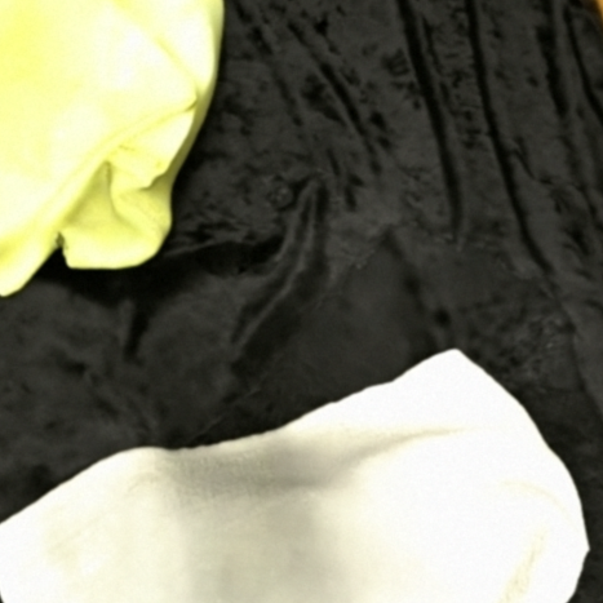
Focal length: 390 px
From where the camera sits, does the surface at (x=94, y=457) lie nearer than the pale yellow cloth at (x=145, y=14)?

Yes.

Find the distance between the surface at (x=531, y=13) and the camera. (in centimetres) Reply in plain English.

The distance from the camera to the surface at (x=531, y=13) is 29 centimetres.

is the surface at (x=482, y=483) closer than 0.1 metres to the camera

No.

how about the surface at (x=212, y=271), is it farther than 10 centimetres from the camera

Yes.

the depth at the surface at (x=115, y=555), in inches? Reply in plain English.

Looking through the camera, the surface at (x=115, y=555) is about 6 inches away.

